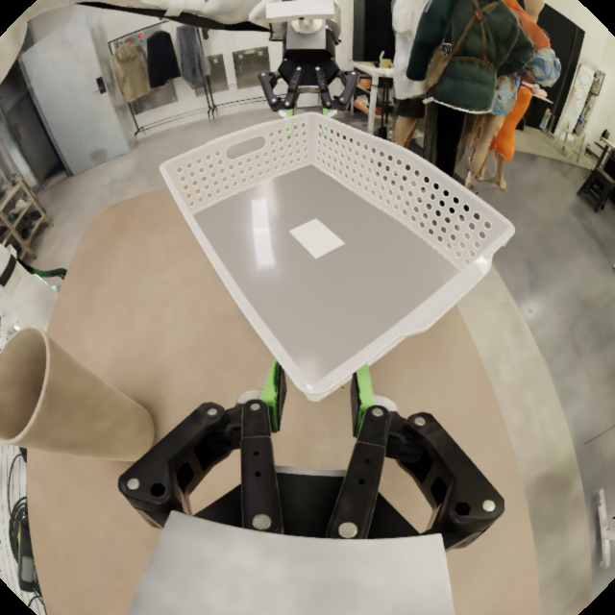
Q: Where along the depth axis is the spot at pixel [515, 413], counting from the camera in inches? A rough figure will do. Digits only.
A: 40
Q: depth from camera for the spot at pixel [30, 368]
Give it in inches. A rough figure will do. Digits only.
A: 6
Q: Say which is nearer to the lens: the white plastic basket @ [328, 266] or the beige cup @ [81, 412].
A: beige cup
Q: Work out how far the spot at pixel [165, 292] is from the camera's viewpoint. Give it in inches. A rough figure will do. Digits only.
A: 14
Q: The spot at pixel [548, 348] is how far from the camera in inches? A rough figure will do. Digits only.
A: 46
Q: What's the range from the camera to the spot at pixel [264, 80] in inches? A rough figure will do. Digits only.
A: 11
Q: How far away does the spot at pixel [128, 519] sit from the point where this was shot in inches? A rough figure will do. Digits only.
A: 7
